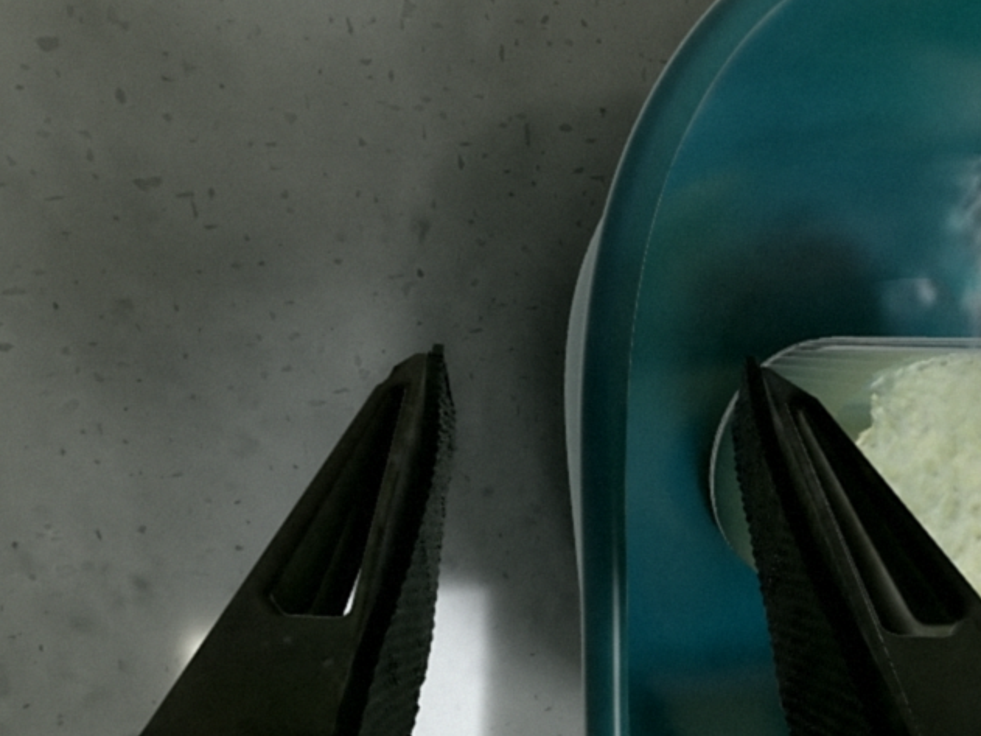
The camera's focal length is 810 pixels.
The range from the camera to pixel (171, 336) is 17 cm.
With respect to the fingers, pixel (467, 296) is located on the left.
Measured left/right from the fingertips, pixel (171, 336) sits 9 cm left.
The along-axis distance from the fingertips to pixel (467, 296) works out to 6 cm.
